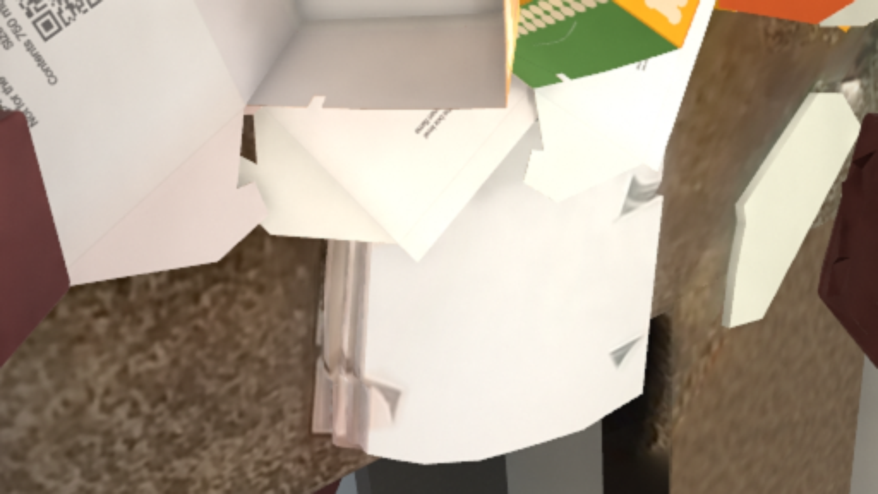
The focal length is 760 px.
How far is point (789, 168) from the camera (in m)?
0.787
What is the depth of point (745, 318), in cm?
79.7
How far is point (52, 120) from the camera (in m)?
0.253
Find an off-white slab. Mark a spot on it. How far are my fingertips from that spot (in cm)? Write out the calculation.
Where the fingertips would meet: pixel (436, 204), depth ≈ 8.1 cm
Off-white slab: pixel (827, 144), depth ≈ 82.7 cm
Forward = object depth - fingertip depth = 82.7 - 8.1 = 74.6 cm
Right of the fingertips ≈ 42.4 cm
Down from the fingertips ≈ -10.7 cm
Straight-line distance = sqrt(forward^2 + right^2 + down^2) = sqrt(74.6^2 + 42.4^2 + (-10.7)^2) = 86.5 cm
